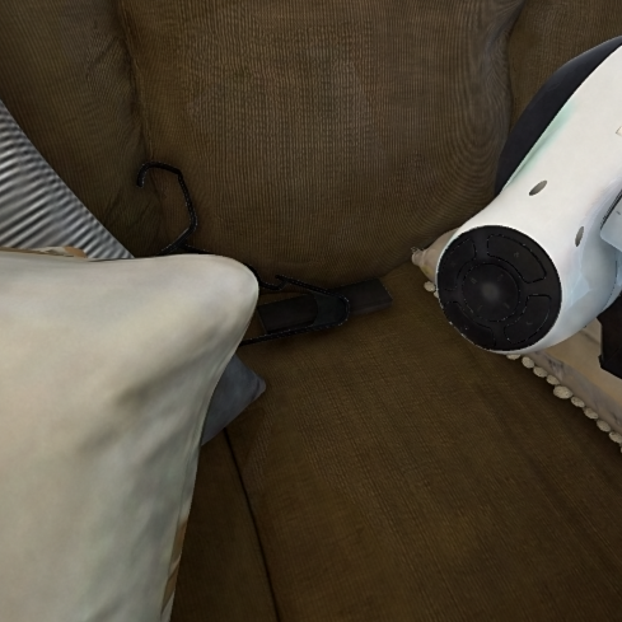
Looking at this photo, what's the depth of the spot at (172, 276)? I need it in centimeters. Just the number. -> 26.0
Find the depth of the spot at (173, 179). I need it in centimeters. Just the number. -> 62.6
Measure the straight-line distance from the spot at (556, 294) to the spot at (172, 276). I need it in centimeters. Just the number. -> 18.7
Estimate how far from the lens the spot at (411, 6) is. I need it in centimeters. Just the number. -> 59.9
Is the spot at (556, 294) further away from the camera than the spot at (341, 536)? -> Nope
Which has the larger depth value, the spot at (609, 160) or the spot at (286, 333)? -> spot at (286, 333)
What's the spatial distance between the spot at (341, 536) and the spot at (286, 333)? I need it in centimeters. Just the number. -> 26.3
